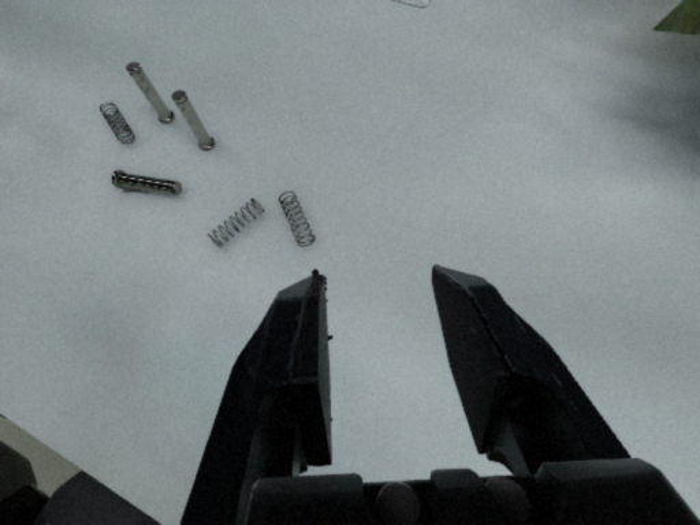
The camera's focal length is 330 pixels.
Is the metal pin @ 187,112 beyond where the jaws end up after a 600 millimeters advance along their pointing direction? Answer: No.
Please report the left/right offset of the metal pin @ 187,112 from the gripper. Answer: Left: 14.4 centimeters.
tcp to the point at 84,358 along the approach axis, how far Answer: 9.0 centimeters.
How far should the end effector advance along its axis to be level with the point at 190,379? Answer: 7.4 centimeters.
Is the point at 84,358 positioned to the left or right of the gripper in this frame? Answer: Left.
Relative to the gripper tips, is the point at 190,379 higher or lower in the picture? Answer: Lower.
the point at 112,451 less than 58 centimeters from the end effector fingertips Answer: Yes.
